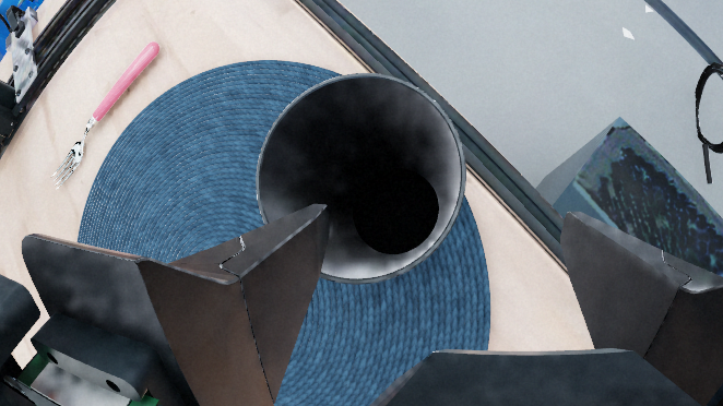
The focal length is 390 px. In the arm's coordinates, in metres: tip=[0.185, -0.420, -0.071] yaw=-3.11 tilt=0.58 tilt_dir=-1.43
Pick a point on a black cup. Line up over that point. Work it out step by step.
Black cup: pixel (405, 167)
Spot straight below the gripper: (447, 231)
Offset right in the picture ≈ -0.028 m
Offset up in the picture ≈ 0.047 m
Picture right, in the arm's axes = (cos(yaw), sin(yaw)) = (cos(-3.11), sin(-3.11)) = (-1.000, -0.032)
Picture up, in the arm's axes = (-sin(yaw), cos(yaw)) = (0.032, -1.000)
Move = offset right × picture right + offset up × picture up = -0.028 × (-1.000, -0.032) + 0.047 × (0.032, -1.000) = (0.030, -0.046) m
Target = tip + move = (0.185, -0.420) + (0.030, -0.046) = (0.215, -0.466) m
Distance to move = √(0.030² + (-0.046)²) = 0.055 m
Lined up already (within 0.02 m)? 0.055 ≥ 0.02, so no
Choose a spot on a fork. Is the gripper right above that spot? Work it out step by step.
Fork: pixel (141, 61)
Spot straight below the gripper: (447, 231)
Offset right in the picture ≈ -0.284 m
Offset up in the picture ≈ 0.142 m
Picture right, in the arm's axes = (cos(yaw), sin(yaw)) = (cos(-3.11), sin(-3.11)) = (-1.000, -0.032)
Picture up, in the arm's axes = (-sin(yaw), cos(yaw)) = (0.032, -1.000)
Move = offset right × picture right + offset up × picture up = -0.284 × (-1.000, -0.032) + 0.142 × (0.032, -1.000) = (0.289, -0.133) m
Target = tip + move = (0.185, -0.420) + (0.289, -0.133) = (0.474, -0.553) m
Distance to move = √(0.289² + (-0.133)²) = 0.318 m
Lined up (within 0.02 m)? 0.318 ≥ 0.02, so no
